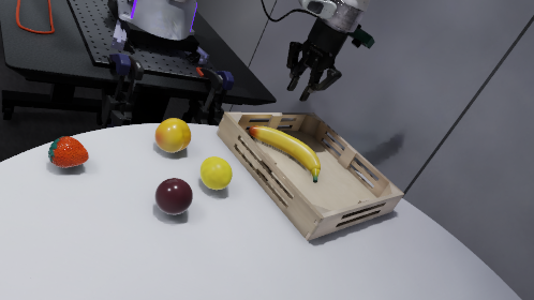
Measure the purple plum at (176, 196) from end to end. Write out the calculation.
Real span ≈ 5.2 cm
Edges: (154, 196), (193, 196)
Span in the image = 193 - 154 = 39 px
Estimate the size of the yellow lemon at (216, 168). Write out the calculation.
Real span ≈ 5.3 cm
Edges: (216, 156), (216, 189)
Span in the image = 189 - 156 = 33 px
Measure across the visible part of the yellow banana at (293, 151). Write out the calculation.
Real span ≈ 15.5 cm
Edges: (260, 126), (319, 170)
Span in the image = √((319 - 260)² + (170 - 126)²) = 74 px
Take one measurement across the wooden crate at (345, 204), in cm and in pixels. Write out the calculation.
Real span ≈ 32.6 cm
Edges: (239, 112), (361, 222)
Span in the image = √((361 - 239)² + (222 - 112)²) = 164 px
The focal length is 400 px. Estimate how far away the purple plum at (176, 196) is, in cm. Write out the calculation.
Depth = focal length · real span / span in the image = 400 · 5.2 / 39 = 53.3 cm
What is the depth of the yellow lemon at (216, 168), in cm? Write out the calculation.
Depth = focal length · real span / span in the image = 400 · 5.3 / 33 = 64.2 cm
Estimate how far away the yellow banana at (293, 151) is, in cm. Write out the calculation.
Depth = focal length · real span / span in the image = 400 · 15.5 / 74 = 83.8 cm
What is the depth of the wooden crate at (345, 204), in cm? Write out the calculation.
Depth = focal length · real span / span in the image = 400 · 32.6 / 164 = 79.5 cm
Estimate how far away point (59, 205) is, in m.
0.51
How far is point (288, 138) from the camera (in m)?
0.85
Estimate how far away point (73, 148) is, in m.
0.55
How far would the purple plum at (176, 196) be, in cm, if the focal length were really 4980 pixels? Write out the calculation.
Depth = focal length · real span / span in the image = 4980 · 5.2 / 39 = 664.0 cm
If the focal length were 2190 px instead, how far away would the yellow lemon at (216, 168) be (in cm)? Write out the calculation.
Depth = focal length · real span / span in the image = 2190 · 5.3 / 33 = 351.7 cm
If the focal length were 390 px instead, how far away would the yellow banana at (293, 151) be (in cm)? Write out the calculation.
Depth = focal length · real span / span in the image = 390 · 15.5 / 74 = 81.7 cm
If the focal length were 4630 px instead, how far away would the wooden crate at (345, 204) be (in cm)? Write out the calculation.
Depth = focal length · real span / span in the image = 4630 · 32.6 / 164 = 920.4 cm
